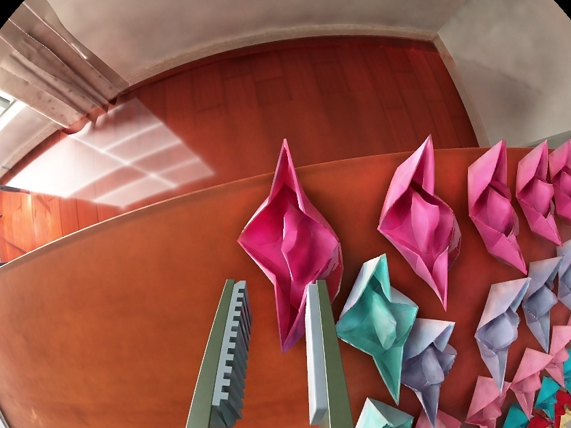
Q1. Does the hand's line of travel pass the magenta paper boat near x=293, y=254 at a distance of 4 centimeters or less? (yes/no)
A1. Yes.

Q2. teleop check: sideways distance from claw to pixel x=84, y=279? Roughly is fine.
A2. 12 centimeters to the left.

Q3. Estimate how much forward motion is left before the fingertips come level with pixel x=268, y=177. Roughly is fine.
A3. About 5 centimeters.

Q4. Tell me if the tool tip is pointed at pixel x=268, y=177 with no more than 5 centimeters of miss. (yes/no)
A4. Yes.

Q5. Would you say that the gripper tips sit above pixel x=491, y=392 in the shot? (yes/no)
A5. Yes.

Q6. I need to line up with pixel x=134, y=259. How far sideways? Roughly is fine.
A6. 8 centimeters to the left.

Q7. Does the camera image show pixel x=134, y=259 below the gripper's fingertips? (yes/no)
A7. No.

